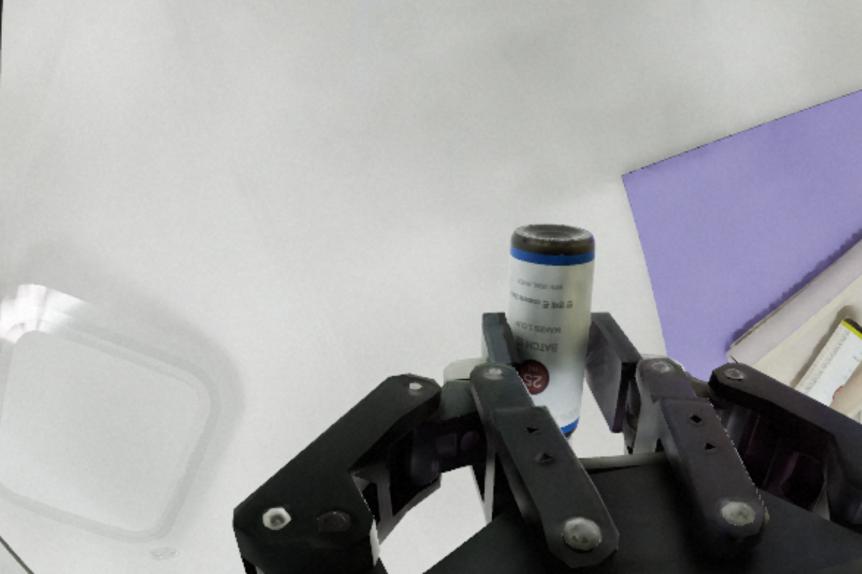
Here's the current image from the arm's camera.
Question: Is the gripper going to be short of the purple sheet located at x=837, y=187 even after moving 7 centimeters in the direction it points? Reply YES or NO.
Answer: YES.

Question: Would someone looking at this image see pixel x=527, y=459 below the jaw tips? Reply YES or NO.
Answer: YES.

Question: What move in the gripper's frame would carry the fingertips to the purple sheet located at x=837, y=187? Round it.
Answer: 19 centimeters to the right / 4 centimeters up / 10 centimeters forward.

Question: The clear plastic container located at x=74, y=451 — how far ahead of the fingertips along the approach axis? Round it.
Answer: Around 6 centimeters.

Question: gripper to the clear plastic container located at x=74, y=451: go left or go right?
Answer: Left.

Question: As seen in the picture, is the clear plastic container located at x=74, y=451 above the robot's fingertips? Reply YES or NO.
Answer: NO.

